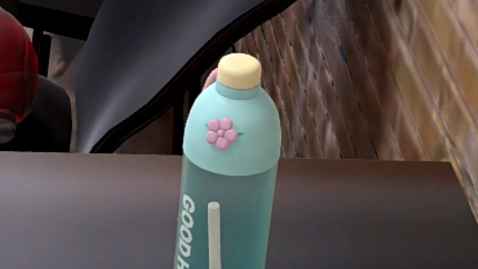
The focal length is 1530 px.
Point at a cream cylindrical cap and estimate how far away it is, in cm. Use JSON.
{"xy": [246, 65], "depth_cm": 118.7}
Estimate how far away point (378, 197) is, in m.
1.553
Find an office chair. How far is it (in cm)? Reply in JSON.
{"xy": [186, 17], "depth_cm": 201.7}
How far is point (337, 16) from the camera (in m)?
2.257
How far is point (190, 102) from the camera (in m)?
2.602
